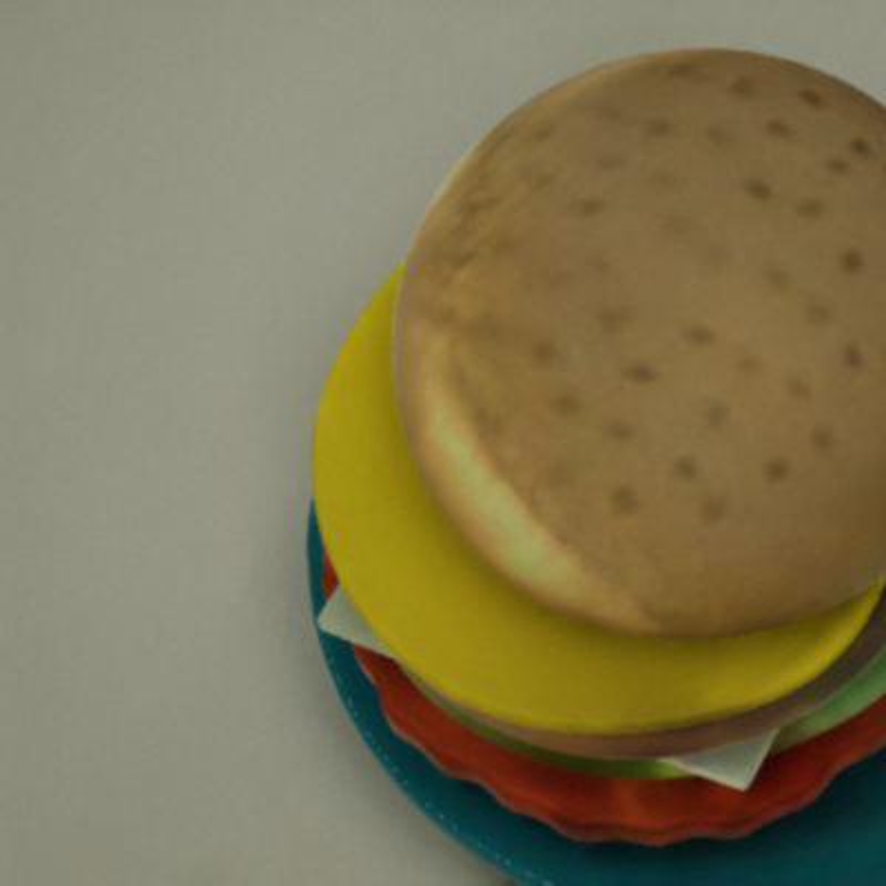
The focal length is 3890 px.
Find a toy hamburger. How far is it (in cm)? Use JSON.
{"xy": [756, 359], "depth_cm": 39.7}
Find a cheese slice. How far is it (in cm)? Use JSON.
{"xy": [410, 583], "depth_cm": 41.1}
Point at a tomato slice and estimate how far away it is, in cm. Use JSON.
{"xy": [583, 794], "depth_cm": 42.7}
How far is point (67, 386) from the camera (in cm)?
47.8
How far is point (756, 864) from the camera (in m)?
0.436
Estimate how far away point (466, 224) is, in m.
0.410
